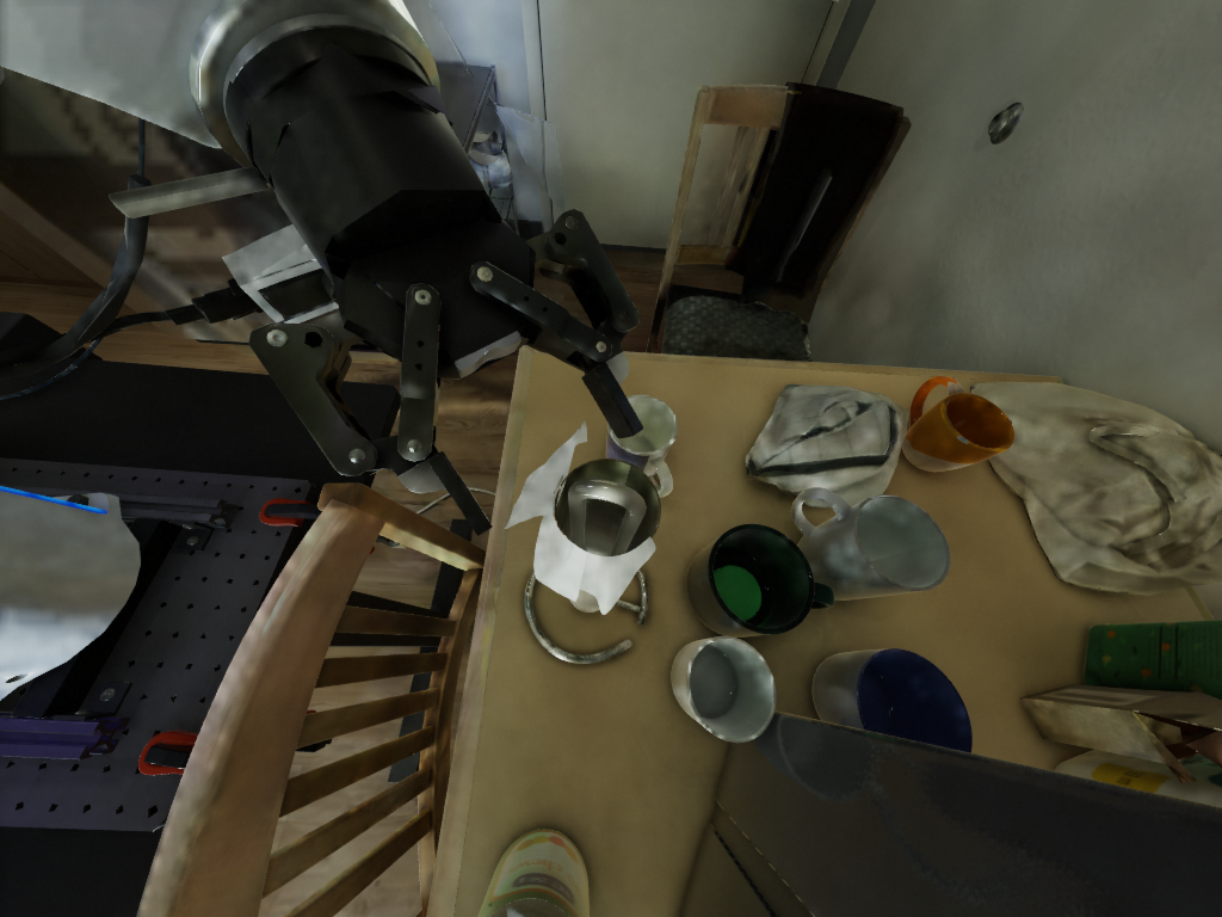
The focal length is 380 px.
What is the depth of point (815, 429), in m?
0.476
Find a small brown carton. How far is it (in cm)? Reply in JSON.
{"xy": [1148, 727], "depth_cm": 31.5}
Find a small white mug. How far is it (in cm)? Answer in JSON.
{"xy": [717, 668], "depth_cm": 39.2}
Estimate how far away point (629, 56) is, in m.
1.262
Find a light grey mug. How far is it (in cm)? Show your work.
Pixel: (901, 558)
Edges: (867, 499), (877, 596)
Span in the image = sqrt((877 - 867)^2 + (596 - 499)^2) = 98 px
Real span ≈ 9.3 cm
Depth = focal length * real span / span in the image = 380 * 9.3 / 98 = 36.1 cm
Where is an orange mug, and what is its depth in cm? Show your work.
Pixel: (940, 447)
Edges: (910, 407), (990, 457)
Span in the image = sqrt((990 - 910)^2 + (457 - 407)^2) = 94 px
Real span ≈ 12.0 cm
Depth = focal length * real span / span in the image = 380 * 12.0 / 94 = 48.5 cm
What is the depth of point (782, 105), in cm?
80.8
